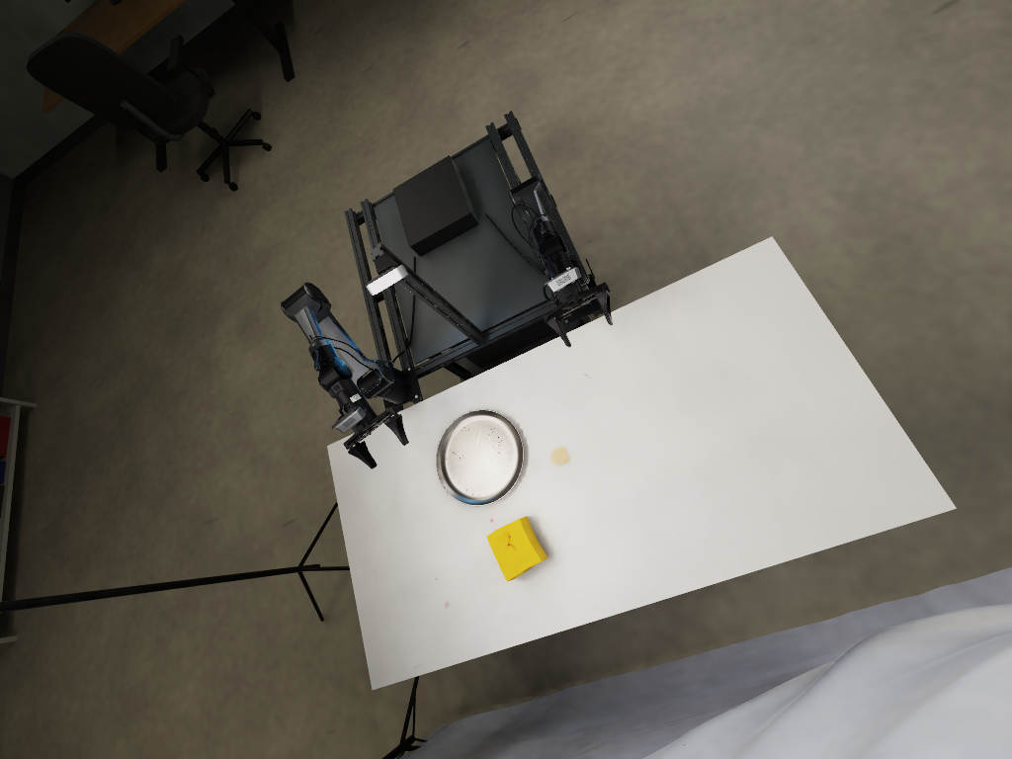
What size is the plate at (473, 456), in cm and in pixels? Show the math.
Actual size ≈ 26.5 cm
Opposite edges: (479, 409), (479, 505)
Size in pixels = 505 − 409 = 96 px
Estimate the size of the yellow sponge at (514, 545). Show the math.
Actual size ≈ 11.5 cm
Opposite edges: (505, 525), (527, 570)
Size in pixels = √((527 − 505)² + (570 − 525)²) = 50 px
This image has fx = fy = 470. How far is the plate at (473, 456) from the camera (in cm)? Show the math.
Distance = focal length × actual size / size in pixels = 470 × 26.5 / 96 = 129.7 cm
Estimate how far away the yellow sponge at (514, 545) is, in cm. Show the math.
Distance = focal length × actual size / size in pixels = 470 × 11.5 / 50 = 108.1 cm
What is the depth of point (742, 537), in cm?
104.4
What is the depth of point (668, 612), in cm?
171.0
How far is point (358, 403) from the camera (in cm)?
112.8
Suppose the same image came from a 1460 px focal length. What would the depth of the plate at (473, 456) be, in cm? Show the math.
Distance = focal length × actual size / size in pixels = 1460 × 26.5 / 96 = 403.0 cm
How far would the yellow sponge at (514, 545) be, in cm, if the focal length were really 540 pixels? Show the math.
Distance = focal length × actual size / size in pixels = 540 × 11.5 / 50 = 124.2 cm
